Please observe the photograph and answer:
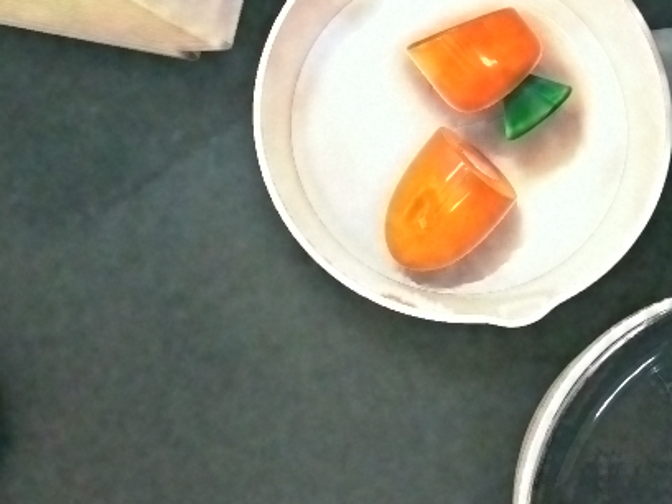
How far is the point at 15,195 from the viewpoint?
30.1 centimetres

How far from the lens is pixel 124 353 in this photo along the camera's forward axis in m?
0.293

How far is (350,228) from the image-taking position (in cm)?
28.5

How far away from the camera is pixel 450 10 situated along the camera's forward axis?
29.2 cm

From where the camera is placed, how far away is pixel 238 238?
294mm

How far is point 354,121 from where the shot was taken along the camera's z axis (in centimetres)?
29.2

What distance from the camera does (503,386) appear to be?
0.284 meters
